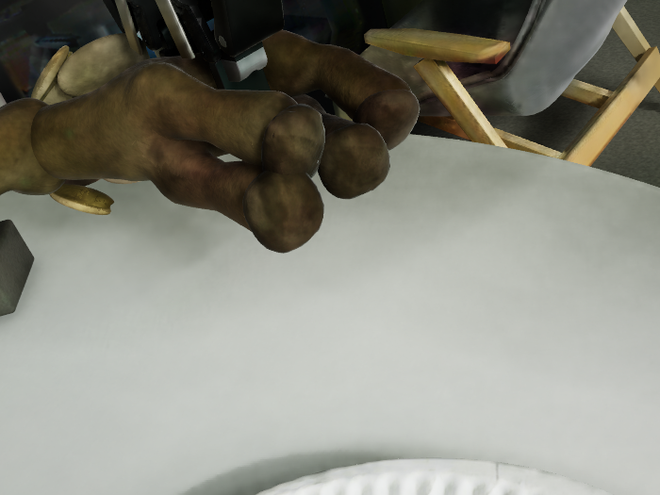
> Estimate depth: the spot at [114, 97]. Answer in centimetres. No need to be exact.
35 centimetres
> Check which of the spot at [364, 489] and the spot at [123, 383] is farther from the camera.
The spot at [123, 383]
> So how far away from us is the brown plush toy at [121, 99] in this picture? Answer in centimetres. No need to be exact.
35 centimetres
> How far is the brown plush toy at [121, 99] located from the spot at [251, 322]? Answer in centimetres. No need to be exact.
11 centimetres
> Please report the distance between the lens and the spot at [441, 355]. Answer in centimetres. No need to be exact.
33 centimetres
> Checking: how far is the spot at [441, 355] from the spot at [140, 116]? Answer in centimetres. No need to be exact.
16 centimetres
> So how far away from us is the spot at [251, 322] in this picture? Answer in centimetres. No need to be exact.
38 centimetres
